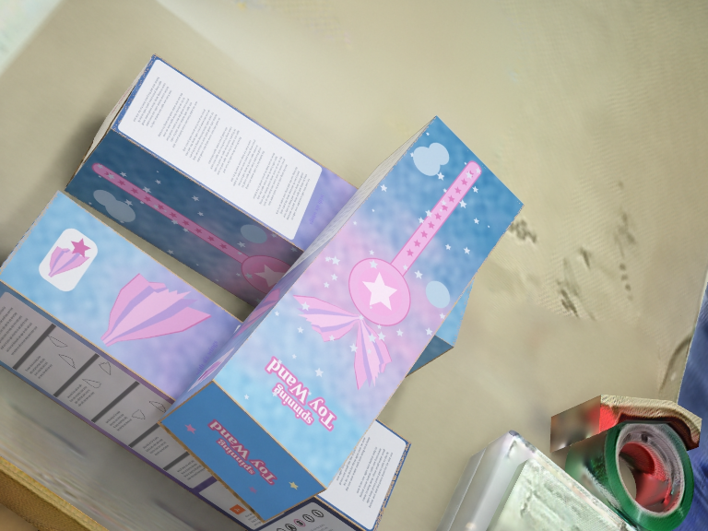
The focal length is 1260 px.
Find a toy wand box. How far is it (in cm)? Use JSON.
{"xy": [294, 418], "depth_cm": 80.0}
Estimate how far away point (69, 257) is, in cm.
85.9
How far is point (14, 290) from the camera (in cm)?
82.7
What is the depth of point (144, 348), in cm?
86.0
